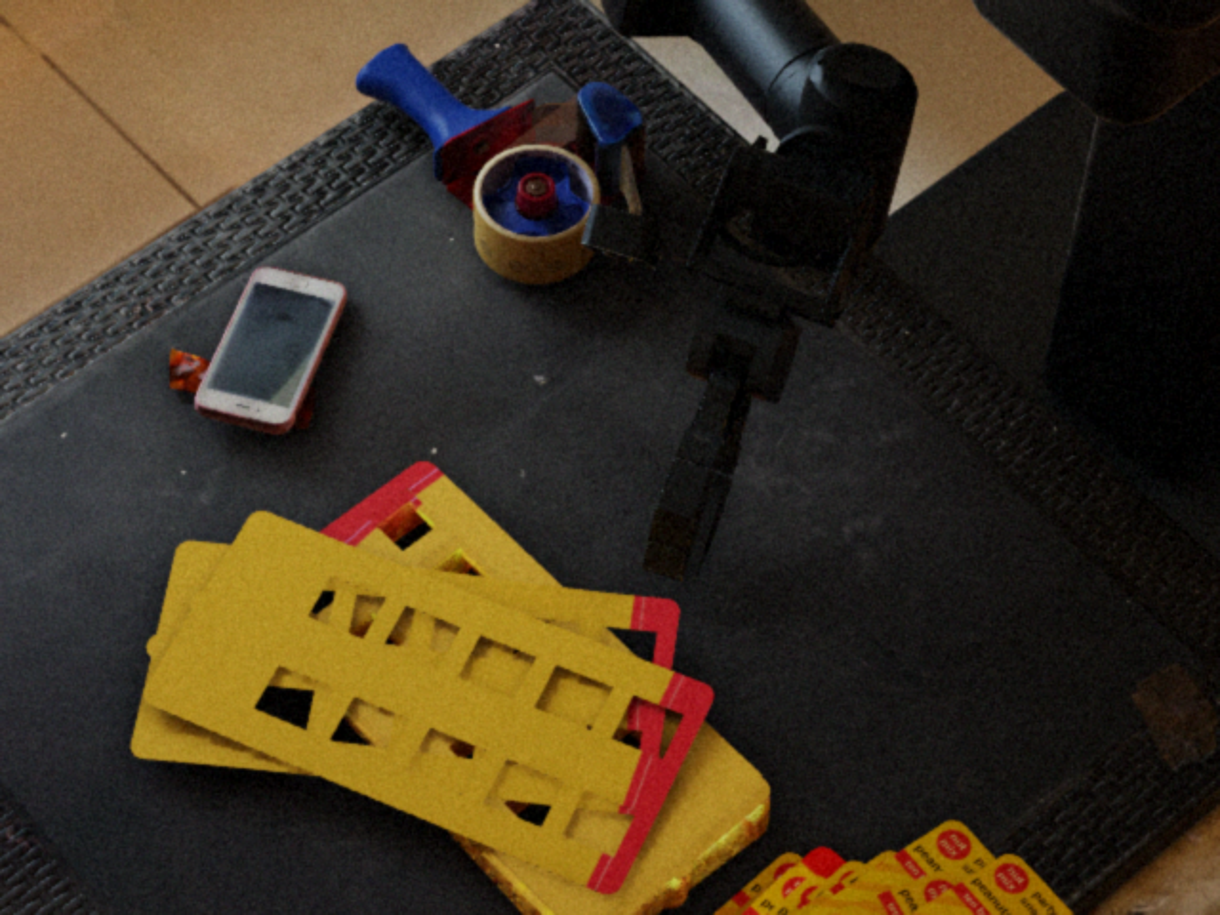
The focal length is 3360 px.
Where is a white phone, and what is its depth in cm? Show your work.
Position in the image: (248, 355)
Endpoints: (226, 329), (316, 369)
Size in pixels = sqrt((316 - 226)**2 + (369 - 329)**2) = 98 px
Actual size ~ 7.2 cm
Depth = focal length * actual size / size in pixels = 3360 * 7.2 / 98 = 246.9 cm
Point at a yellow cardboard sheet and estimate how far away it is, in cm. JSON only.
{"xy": [572, 610], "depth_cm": 219.7}
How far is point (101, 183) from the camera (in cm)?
336.7
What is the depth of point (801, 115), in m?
2.228
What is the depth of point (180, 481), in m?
2.278
